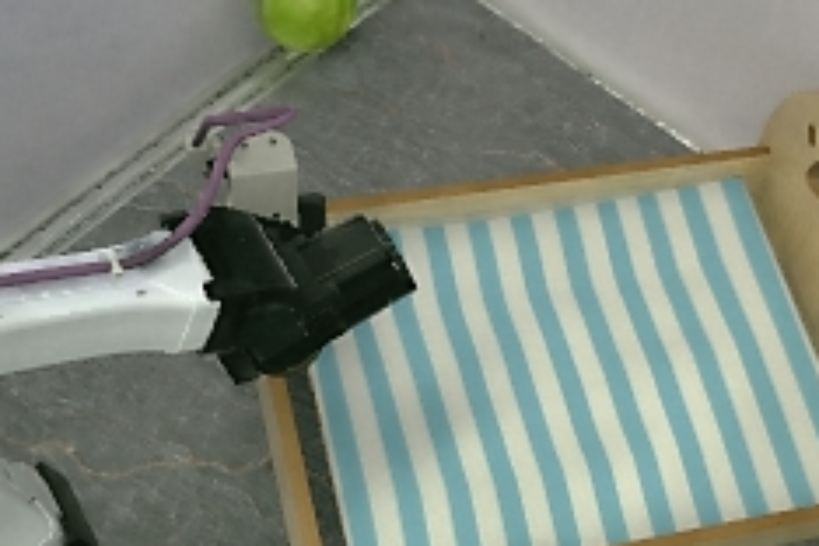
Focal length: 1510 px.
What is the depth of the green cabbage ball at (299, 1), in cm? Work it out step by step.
True span: about 10.4 cm
Edges: (248, 1), (357, 1)
Span in pixels = 357 - 248 = 109 px
Depth = focal length * true span / span in pixels = 1510 * 10.4 / 109 = 144.1 cm
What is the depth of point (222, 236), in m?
0.93
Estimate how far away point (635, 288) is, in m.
1.30
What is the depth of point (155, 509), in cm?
122.5
